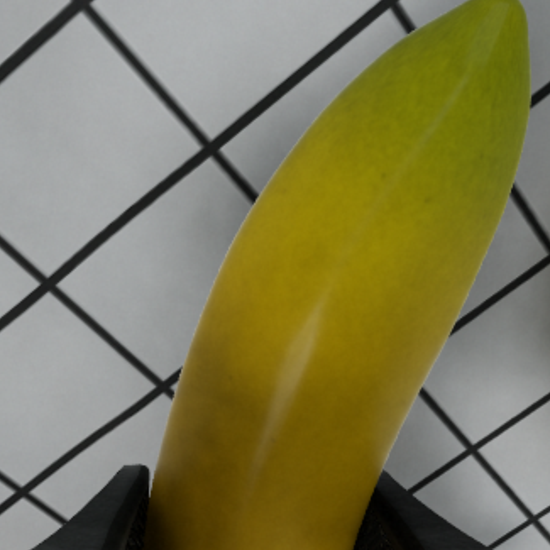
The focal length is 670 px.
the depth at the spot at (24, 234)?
14.3 cm
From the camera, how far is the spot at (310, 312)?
9.9 cm
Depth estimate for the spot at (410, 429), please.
19.4 cm
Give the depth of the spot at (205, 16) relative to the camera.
13.0 cm
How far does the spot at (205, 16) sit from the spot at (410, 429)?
12.4 cm
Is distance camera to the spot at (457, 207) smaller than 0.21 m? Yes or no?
yes
